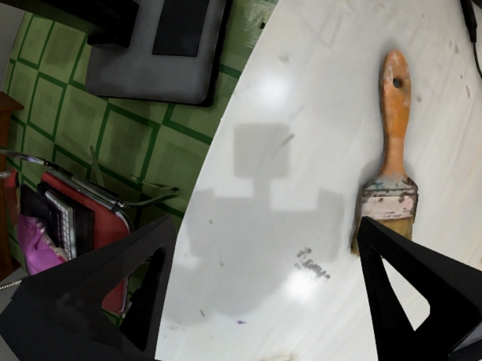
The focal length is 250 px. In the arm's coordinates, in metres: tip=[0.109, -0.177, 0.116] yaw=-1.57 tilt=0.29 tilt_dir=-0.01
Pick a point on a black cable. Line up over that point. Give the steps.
Black cable: at (467, 5)
Going straight down, the gripper lands at: (267, 174)
Offset right in the picture ≈ 0.218 m
Offset up in the picture ≈ 0.193 m
Picture right, in the arm's axes = (cos(yaw), sin(yaw)) = (cos(-1.57), sin(-1.57)) = (0.001, -1.000)
Picture up, in the arm's axes = (-sin(yaw), cos(yaw)) = (1.000, 0.001)
Move = offset right × picture right + offset up × picture up = 0.218 × (0.001, -1.000) + 0.193 × (1.000, 0.001) = (0.193, -0.218) m
Target = tip + move = (0.109, -0.177) + (0.193, -0.218) = (0.302, -0.395) m
Length of the move = √(0.193² + (-0.218)²) = 0.291 m
Already lined up (within 0.02 m)? 0.291 ≥ 0.02, so no
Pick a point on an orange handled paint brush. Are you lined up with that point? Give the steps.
Orange handled paint brush: at (387, 190)
Going straight down, the gripper lands at: (267, 174)
Offset right in the picture ≈ 0.109 m
Offset up in the picture ≈ -0.011 m
Picture right, in the arm's axes = (cos(yaw), sin(yaw)) = (cos(-1.57), sin(-1.57)) = (0.001, -1.000)
Picture up, in the arm's axes = (-sin(yaw), cos(yaw)) = (1.000, 0.001)
Move = offset right × picture right + offset up × picture up = 0.109 × (0.001, -1.000) + (-0.011) × (1.000, 0.001) = (-0.011, -0.109) m
Target = tip + move = (0.109, -0.177) + (-0.011, -0.109) = (0.098, -0.286) m
Length of the move = √((-0.011)² + (-0.109)²) = 0.110 m
Lined up (within 0.02 m)? 0.110 ≥ 0.02, so no
